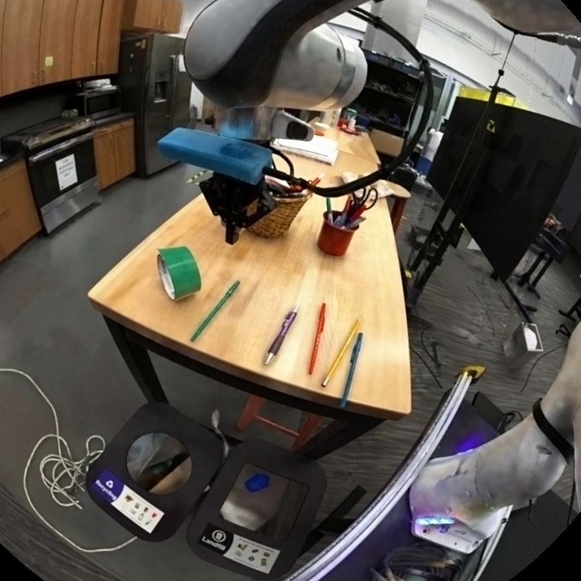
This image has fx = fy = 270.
At what distance from the camera does point 333,443 appear (cm)? Digits only. 56.5
How far away does the green tape seen at 170,259 sit from the point where this was shot (cm)? Digits only. 38.8
Say the depth of the landfill waste bin seen at 259,516. Answer in cm. Digits only. 69.1
